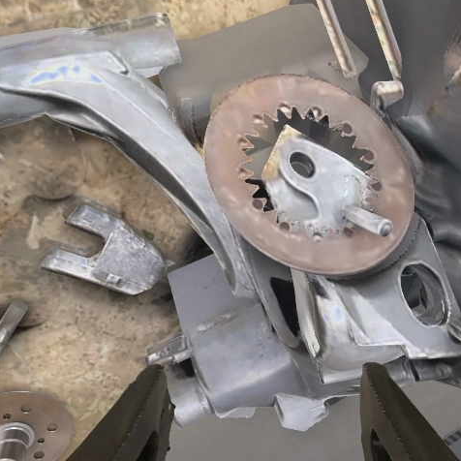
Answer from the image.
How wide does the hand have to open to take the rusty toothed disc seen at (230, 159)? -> I'd estimate 11.5 cm.
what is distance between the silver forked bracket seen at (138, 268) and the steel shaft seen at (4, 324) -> Roughly 12.4 cm in a straight line.
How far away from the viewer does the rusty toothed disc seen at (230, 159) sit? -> 19.4 cm.
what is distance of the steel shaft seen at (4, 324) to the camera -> Close to 33.7 cm.
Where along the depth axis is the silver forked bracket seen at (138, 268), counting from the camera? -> 36.1 cm, roughly.
